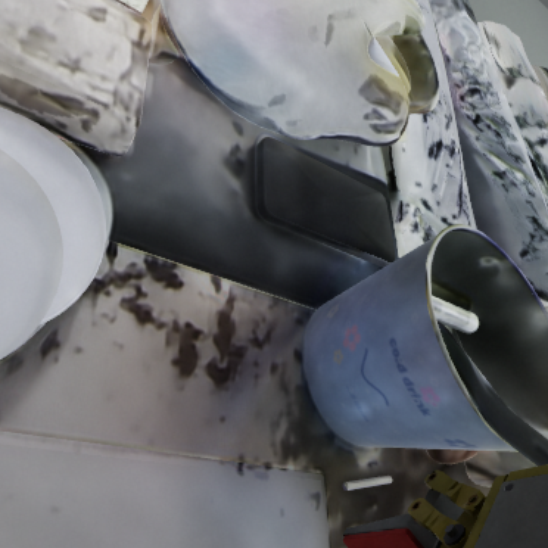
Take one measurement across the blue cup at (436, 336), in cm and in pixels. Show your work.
Physical size ≈ 13.9 cm
Edges: (434, 235), (439, 448)
Apparent size = sqrt((439 - 434)^2 + (448 - 235)^2) = 213 px
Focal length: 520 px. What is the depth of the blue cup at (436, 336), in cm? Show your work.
Distance from the camera = focal length * physical size / apparent size = 520 * 13.9 / 213 = 33.9 cm
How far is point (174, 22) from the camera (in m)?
0.41
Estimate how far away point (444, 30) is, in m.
1.05
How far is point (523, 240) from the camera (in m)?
0.75
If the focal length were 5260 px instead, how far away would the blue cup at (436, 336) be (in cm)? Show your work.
Distance from the camera = focal length * physical size / apparent size = 5260 * 13.9 / 213 = 343.3 cm
